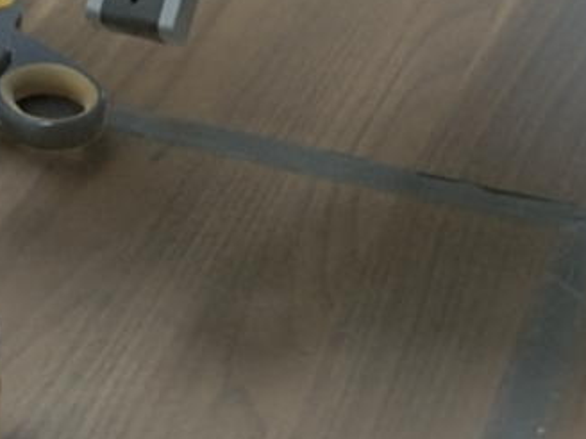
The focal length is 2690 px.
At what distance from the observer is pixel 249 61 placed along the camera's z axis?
1.056 meters

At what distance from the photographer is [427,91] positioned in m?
1.044

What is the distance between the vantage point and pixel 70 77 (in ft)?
3.317

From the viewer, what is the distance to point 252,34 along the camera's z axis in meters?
1.074

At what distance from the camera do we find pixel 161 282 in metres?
0.924

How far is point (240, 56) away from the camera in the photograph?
1059 mm

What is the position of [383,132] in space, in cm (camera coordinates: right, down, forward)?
(3.4, -3.3, 101.6)

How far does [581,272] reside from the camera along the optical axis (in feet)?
3.095

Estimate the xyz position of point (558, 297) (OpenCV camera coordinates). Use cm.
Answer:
(9.2, 2.7, 92.9)

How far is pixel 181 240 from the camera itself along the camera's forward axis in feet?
3.106

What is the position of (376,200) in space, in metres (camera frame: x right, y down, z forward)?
(0.030, -0.007, 0.976)

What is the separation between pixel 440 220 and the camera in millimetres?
967
